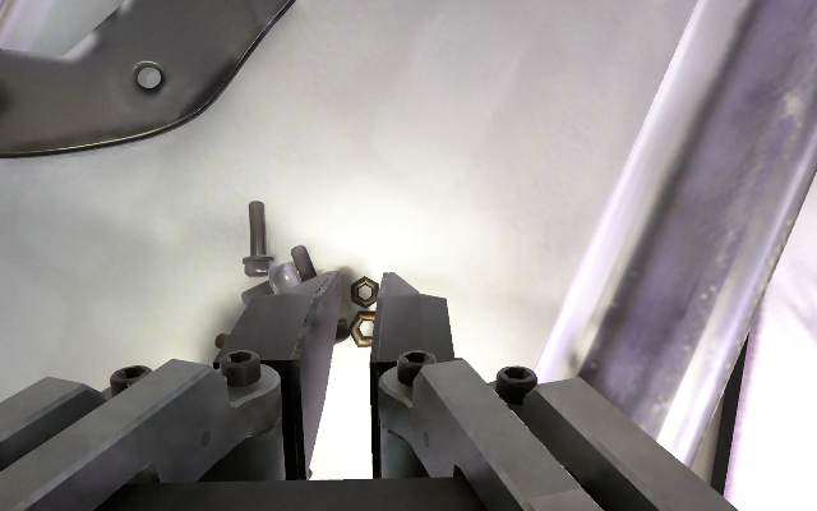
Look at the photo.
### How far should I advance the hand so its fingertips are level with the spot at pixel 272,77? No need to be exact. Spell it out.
three centimetres

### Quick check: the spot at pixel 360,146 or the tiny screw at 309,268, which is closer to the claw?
the tiny screw at 309,268

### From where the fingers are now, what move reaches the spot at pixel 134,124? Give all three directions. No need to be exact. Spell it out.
left: six centimetres; up: three centimetres; forward: two centimetres

